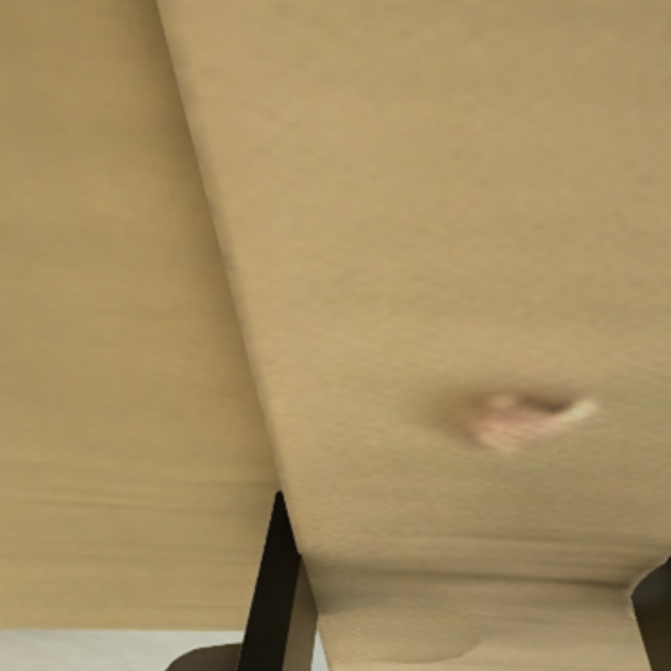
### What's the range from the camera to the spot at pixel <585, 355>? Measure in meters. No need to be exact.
It's 0.06 m away.

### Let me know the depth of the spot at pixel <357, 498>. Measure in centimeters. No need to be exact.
Depth: 8 cm.

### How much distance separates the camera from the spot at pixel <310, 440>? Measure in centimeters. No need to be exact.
Somewhere near 7 cm.

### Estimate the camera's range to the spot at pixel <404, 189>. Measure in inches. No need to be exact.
Roughly 2 in from the viewpoint.

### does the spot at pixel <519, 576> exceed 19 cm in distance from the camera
no

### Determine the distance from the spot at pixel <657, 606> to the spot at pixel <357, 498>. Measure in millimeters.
It comes to 57 mm.

